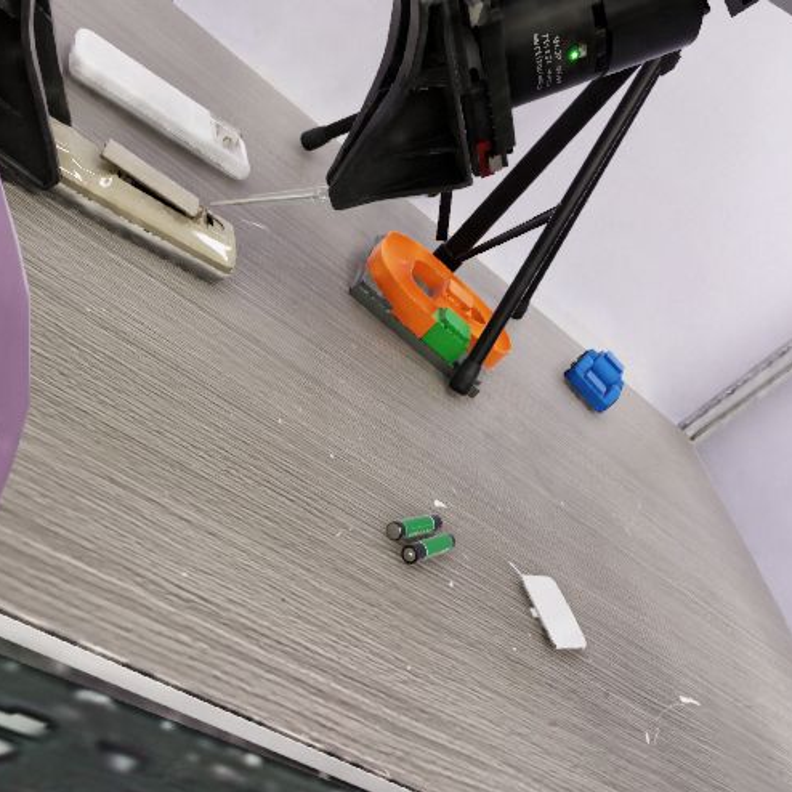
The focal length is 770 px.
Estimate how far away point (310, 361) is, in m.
0.471
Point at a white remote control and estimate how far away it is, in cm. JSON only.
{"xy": [164, 119], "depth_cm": 52.1}
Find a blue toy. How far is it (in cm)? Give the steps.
Pixel: (594, 369)
Edges: (578, 356), (618, 396)
Apparent span = √((618 - 578)² + (396 - 356)²) = 57 px
Real span ≈ 5.9 cm
Depth = focal length × real span / apparent span = 770 × 5.9 / 57 = 79.7 cm
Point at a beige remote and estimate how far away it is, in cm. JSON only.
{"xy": [207, 239], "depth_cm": 43.6}
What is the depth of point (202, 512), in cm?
32.5
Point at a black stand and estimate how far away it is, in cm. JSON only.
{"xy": [557, 231], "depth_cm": 57.5}
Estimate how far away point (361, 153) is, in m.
0.416
